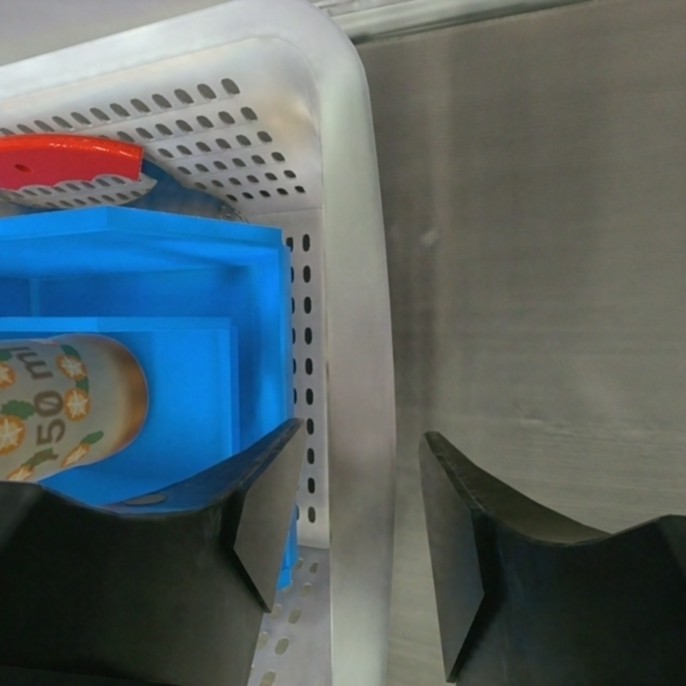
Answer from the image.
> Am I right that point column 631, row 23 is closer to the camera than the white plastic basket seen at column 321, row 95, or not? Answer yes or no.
No
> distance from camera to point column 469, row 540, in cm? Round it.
Roughly 8 centimeters from the viewpoint.
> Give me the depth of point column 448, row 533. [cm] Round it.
It's about 9 centimeters away.
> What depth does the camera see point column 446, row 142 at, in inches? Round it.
About 8 inches.
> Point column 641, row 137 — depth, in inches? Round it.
Close to 7 inches.
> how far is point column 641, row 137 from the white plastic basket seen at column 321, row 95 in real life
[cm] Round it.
About 16 centimeters, straight-line.
